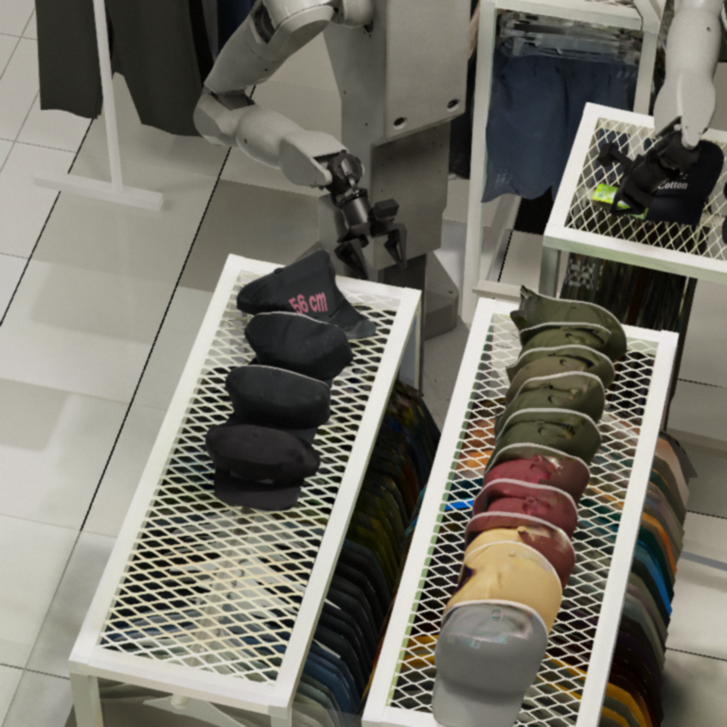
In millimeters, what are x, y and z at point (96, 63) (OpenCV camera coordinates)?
(-676, -758, 6116)

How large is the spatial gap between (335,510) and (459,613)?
1.226 feet

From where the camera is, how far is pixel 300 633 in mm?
4241

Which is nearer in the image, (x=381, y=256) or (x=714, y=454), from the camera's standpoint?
(x=381, y=256)

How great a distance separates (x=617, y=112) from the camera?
5.086 metres

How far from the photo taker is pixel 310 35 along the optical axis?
471.6 cm

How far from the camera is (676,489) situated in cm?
487.2

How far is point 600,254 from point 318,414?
0.725 meters

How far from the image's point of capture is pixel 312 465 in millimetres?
4441

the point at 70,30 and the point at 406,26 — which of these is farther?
the point at 70,30

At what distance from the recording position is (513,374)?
4591 mm

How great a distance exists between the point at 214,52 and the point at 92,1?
48.6cm

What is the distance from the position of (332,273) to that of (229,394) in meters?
0.360

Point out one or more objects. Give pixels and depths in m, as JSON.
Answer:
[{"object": "black cap", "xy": [244, 453], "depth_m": 4.380}, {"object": "white rack", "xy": [594, 12], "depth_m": 5.287}, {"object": "olive cap", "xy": [558, 335], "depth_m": 4.558}]

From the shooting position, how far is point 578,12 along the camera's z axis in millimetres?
5297

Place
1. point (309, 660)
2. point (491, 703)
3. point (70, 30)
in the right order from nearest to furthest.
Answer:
point (491, 703), point (309, 660), point (70, 30)

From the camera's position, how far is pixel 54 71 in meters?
6.194

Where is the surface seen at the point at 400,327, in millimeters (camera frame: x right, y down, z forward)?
(73, -71, 4705)
